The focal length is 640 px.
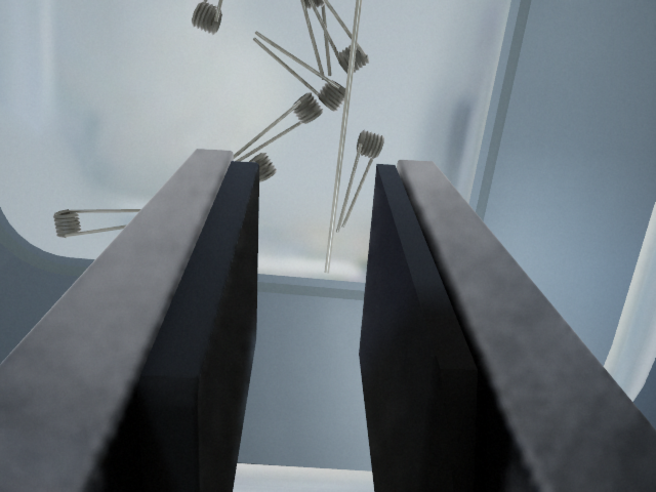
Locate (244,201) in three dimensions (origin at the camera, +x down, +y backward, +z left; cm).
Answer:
(-0.4, -5.7, 0.7)

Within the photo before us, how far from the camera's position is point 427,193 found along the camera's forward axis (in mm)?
60

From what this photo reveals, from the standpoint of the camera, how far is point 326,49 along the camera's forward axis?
0.333 ft

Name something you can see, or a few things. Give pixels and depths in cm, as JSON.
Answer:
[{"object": "metal coil", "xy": [67, 220], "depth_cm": 10.6}, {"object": "straight wire", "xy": [330, 243], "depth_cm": 11.0}]

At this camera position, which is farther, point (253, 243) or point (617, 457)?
point (253, 243)

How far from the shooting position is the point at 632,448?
2.9cm

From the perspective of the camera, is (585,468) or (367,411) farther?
(367,411)

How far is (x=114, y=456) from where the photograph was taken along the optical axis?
2.9cm

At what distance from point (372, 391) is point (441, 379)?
3.0 cm

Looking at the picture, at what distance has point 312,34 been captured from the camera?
9.7 cm

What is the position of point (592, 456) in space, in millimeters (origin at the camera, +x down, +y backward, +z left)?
(9, -28, -12)

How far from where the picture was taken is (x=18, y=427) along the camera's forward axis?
0.090 feet

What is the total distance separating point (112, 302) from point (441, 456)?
21 millimetres

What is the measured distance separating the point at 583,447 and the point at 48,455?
2.3cm

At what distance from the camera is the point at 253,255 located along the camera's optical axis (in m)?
0.07

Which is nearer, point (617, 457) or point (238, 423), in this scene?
point (617, 457)

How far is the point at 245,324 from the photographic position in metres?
0.06

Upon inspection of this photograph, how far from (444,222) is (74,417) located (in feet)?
0.11
